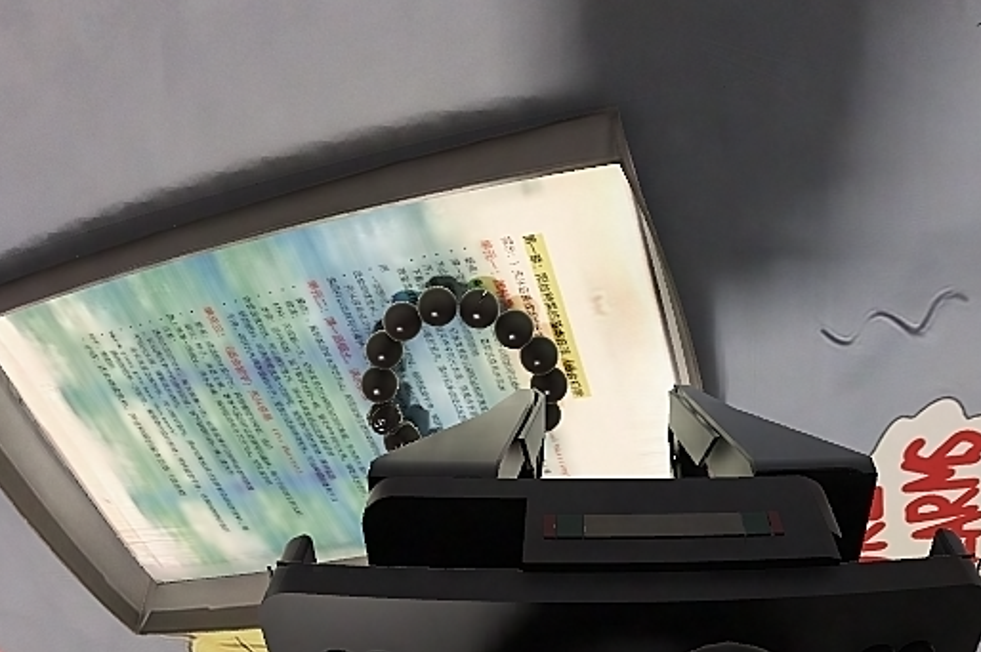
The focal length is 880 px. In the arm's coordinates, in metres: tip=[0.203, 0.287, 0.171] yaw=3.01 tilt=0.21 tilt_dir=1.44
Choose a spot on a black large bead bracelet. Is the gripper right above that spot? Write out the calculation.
Black large bead bracelet: pixel (485, 302)
Going straight down, the gripper lands at: (598, 212)
Error right in the picture ≈ -0.037 m
Error up in the picture ≈ -0.029 m
Picture right, in the arm's axes = (cos(yaw), sin(yaw)) = (cos(3.01), sin(3.01)) = (-0.991, 0.131)
Picture up, in the arm's axes = (-sin(yaw), cos(yaw)) = (-0.131, -0.991)
Move = error right * picture right + error up * picture up = -0.037 * (-0.991, 0.131) + (-0.029) * (-0.131, -0.991) = (0.040, 0.024) m
Target = tip + move = (0.203, 0.287) + (0.040, 0.024) = (0.243, 0.311) m
Length of the move = sqrt(0.040^2 + 0.024^2) = 0.047 m
Lined up (within 0.02 m)? 0.047 >= 0.02, so no
